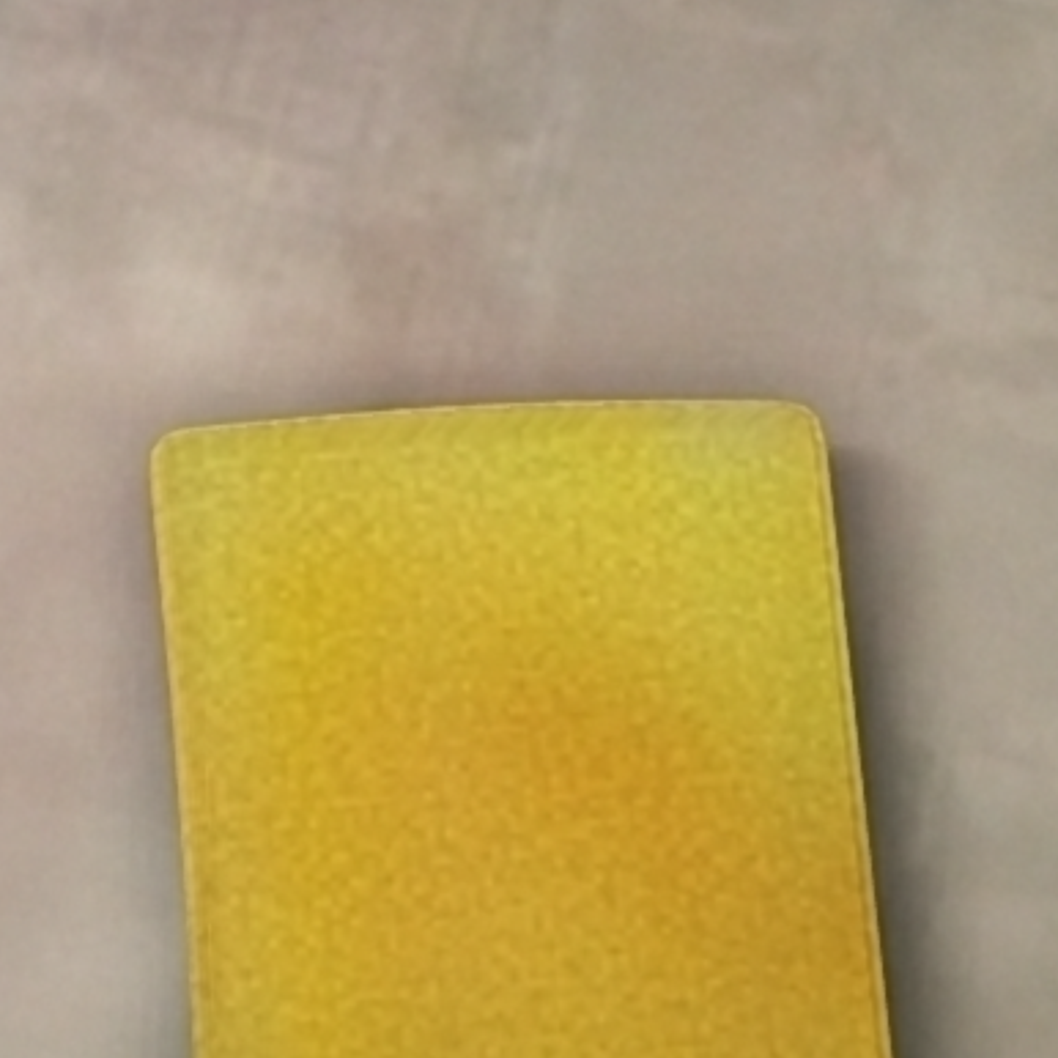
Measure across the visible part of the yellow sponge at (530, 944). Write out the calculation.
Physical span ≈ 6.7 cm
Endpoints: (189, 962), (876, 926)
Apparent span = √((876 - 189)² + (962 - 926)²) = 688 px
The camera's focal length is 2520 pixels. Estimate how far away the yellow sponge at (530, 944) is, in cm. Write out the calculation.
Distance = focal length × physical span / apparent span = 2520 × 6.7 / 688 = 24.5 cm
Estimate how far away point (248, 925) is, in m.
0.248
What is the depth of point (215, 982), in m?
0.247
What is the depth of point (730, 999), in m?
0.245
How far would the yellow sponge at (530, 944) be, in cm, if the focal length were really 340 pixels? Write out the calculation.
Distance = focal length × physical span / apparent span = 340 × 6.7 / 688 = 3.3 cm
